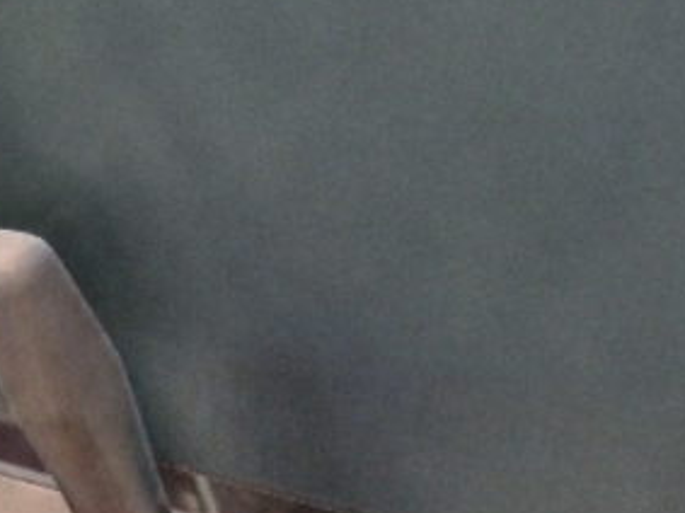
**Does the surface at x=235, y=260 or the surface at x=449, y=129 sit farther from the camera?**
the surface at x=235, y=260

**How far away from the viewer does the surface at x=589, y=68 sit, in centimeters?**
roughly 15.9 cm

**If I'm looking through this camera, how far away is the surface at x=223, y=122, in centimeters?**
roughly 18.8 cm

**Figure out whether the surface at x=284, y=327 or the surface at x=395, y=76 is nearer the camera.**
the surface at x=395, y=76

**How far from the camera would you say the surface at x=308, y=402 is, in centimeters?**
roughly 21.5 cm

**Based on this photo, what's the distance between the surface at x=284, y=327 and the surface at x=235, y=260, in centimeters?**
roughly 1.0 cm

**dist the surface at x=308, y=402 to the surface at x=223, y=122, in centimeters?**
roughly 4.2 cm

